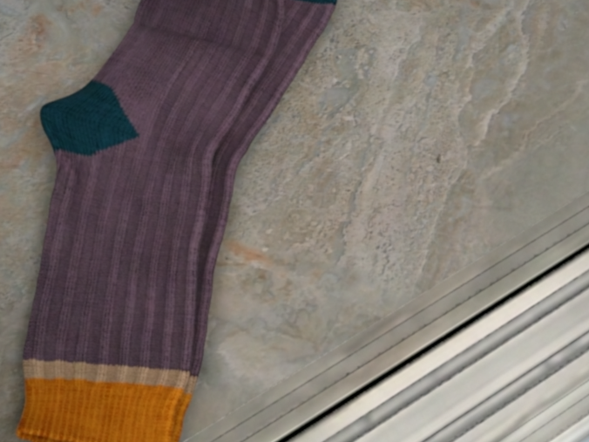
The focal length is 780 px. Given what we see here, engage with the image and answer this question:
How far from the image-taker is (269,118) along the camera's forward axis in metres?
0.474

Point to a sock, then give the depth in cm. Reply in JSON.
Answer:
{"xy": [187, 80], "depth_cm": 46.5}

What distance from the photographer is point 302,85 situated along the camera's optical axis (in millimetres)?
479

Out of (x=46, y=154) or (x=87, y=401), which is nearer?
(x=87, y=401)

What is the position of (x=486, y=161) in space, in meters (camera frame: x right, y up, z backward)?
(0.117, 0.036, -0.466)

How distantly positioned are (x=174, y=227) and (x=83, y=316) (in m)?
0.068

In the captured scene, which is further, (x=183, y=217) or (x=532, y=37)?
(x=532, y=37)

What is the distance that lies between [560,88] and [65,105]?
296 mm

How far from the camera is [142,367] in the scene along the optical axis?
0.426 metres

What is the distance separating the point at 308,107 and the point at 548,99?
15.0cm

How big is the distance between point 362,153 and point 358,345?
0.114 metres

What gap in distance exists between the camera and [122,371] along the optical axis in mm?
425

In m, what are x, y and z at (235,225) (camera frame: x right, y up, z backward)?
(-0.034, -0.003, -0.458)

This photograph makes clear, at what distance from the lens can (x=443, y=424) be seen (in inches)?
16.93

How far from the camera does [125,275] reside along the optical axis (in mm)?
439

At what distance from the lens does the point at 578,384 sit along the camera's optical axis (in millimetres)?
434

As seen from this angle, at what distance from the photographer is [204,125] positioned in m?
0.457

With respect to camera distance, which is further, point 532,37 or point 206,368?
point 532,37
